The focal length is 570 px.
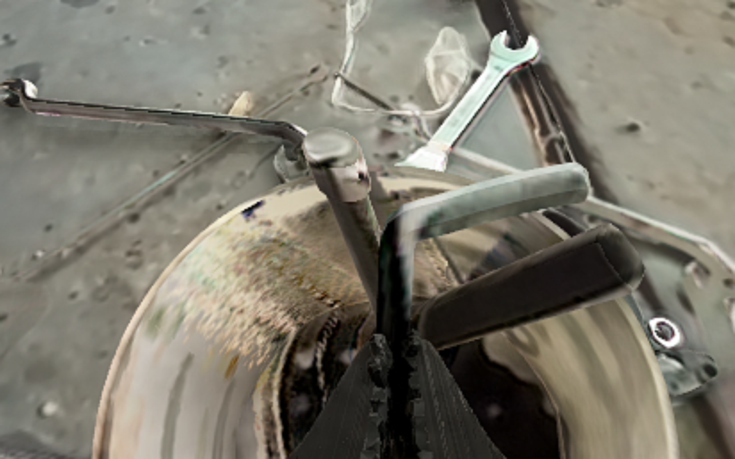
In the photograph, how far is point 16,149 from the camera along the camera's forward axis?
1.178 feet

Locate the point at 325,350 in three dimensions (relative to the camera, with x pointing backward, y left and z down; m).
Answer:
(-0.210, 0.015, 0.043)

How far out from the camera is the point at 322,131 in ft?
0.466

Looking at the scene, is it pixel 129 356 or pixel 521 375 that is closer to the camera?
pixel 129 356

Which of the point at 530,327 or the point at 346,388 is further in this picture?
the point at 530,327

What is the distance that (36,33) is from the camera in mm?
408

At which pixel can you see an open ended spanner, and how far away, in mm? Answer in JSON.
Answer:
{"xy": [452, 127], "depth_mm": 333}

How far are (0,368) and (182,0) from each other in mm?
266

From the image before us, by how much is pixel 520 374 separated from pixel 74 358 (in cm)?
21.9

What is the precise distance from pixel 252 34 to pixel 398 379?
34.4cm

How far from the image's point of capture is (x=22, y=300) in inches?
12.23

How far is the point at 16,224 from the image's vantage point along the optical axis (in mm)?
333

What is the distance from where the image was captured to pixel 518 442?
193 millimetres

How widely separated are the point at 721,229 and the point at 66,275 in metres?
0.350

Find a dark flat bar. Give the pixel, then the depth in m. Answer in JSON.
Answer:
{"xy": [611, 275], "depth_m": 0.121}

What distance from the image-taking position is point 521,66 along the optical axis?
35.6cm

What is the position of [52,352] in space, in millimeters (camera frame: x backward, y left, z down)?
(-296, 156, 60)

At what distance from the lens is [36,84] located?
1.259 ft

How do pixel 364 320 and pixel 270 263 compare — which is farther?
pixel 364 320
